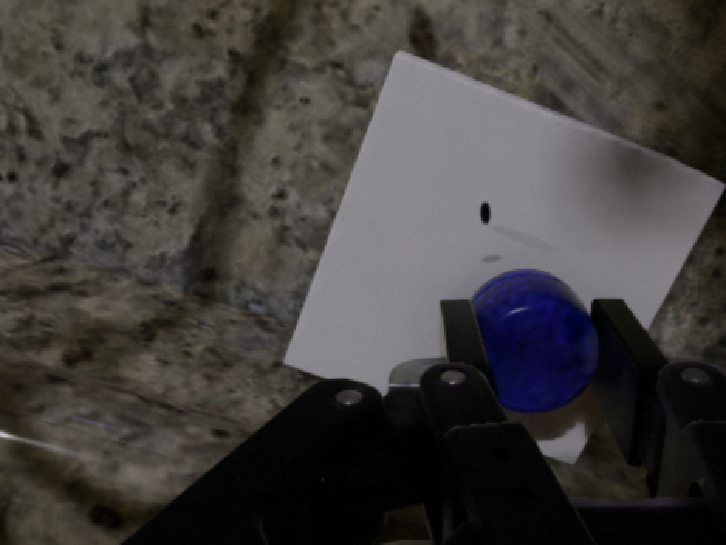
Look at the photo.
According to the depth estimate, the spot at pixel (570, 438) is 0.223 metres from the camera.
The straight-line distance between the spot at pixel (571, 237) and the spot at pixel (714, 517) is 0.123 metres.
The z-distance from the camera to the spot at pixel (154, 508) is 0.159 metres.
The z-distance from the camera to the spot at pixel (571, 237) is 0.202 metres.
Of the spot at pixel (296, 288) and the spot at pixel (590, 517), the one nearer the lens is the spot at pixel (590, 517).
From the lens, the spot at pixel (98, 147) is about 0.251 metres away.
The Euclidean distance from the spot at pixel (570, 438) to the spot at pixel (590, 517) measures 0.138 metres.
